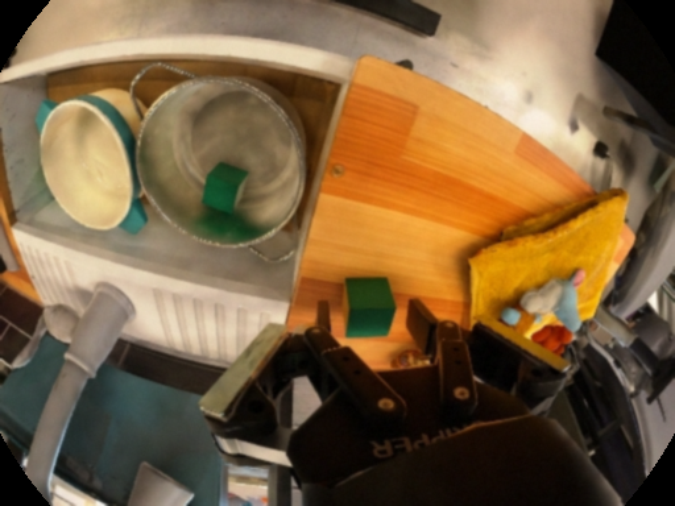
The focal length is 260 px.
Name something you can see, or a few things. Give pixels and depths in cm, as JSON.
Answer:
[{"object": "plush toy", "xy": [564, 307], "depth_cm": 15.2}, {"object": "metal pot", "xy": [182, 153], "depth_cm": 19.8}, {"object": "green cube", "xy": [365, 305], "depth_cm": 15.5}, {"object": "gray faucet spout", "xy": [75, 384], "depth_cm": 10.5}]

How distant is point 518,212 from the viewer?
15.4 centimetres

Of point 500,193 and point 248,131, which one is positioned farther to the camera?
point 248,131

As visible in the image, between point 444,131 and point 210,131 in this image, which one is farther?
point 210,131

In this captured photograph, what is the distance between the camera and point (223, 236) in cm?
20.0

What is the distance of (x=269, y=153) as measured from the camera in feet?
0.686

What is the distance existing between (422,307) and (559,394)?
285 mm

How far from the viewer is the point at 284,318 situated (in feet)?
0.644

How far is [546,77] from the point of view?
524 mm

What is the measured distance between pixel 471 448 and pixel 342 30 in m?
0.736

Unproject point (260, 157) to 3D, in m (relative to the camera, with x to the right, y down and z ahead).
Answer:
(-0.067, -0.083, 0.211)

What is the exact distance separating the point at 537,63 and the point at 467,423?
978 mm

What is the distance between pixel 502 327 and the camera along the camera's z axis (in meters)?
0.108

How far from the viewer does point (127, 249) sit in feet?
0.597

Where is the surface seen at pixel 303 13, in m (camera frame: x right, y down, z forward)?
(-0.082, -0.583, 0.452)

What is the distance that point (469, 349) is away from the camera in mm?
117

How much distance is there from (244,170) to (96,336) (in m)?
0.189
